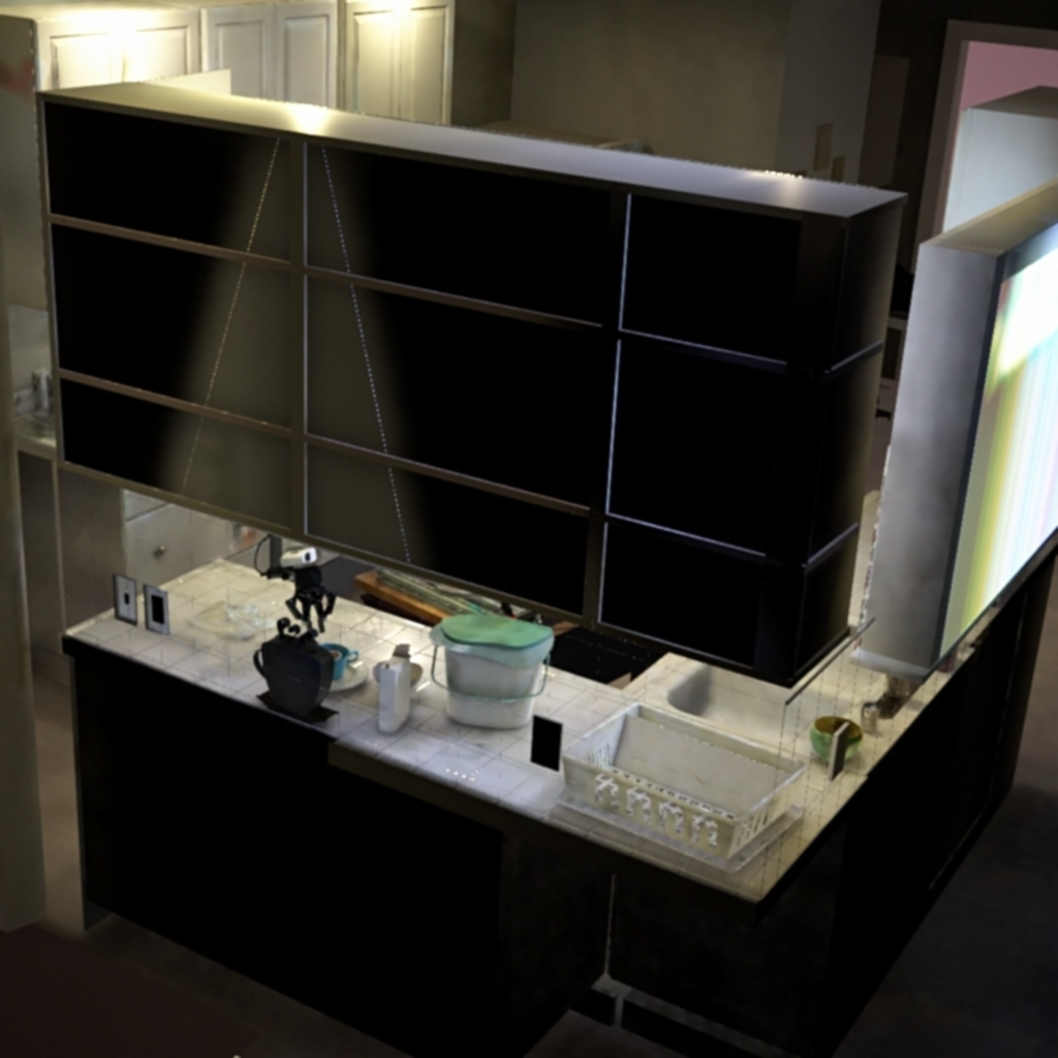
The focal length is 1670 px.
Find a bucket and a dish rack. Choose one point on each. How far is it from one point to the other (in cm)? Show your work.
Bucket: pixel (519, 653), depth ≈ 385.9 cm
Dish rack: pixel (668, 740), depth ≈ 372.7 cm
Difference in the image plane ≈ 38.3 cm
Depth difference = 385.9 − 372.7 = 13.2 cm
Straight-line distance = √(difference in the image plane² + depth difference²) = √(38.3² + 13.2²) = 40.5 cm
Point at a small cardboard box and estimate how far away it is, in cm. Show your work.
Pixel: (394, 687)
Edge pixels: (392, 734), (396, 645)
Size in the image = √((396 − 392)² + (734 − 645)²) = 89 px
Real size ≈ 20.8 cm
Distance = focal length × real size / size in the image = 1670 × 20.8 / 89 = 390.3 cm
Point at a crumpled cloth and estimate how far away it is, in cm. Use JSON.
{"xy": [237, 631], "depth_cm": 433.6}
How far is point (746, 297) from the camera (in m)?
2.99
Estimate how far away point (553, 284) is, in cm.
320.0
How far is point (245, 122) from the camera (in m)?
3.50
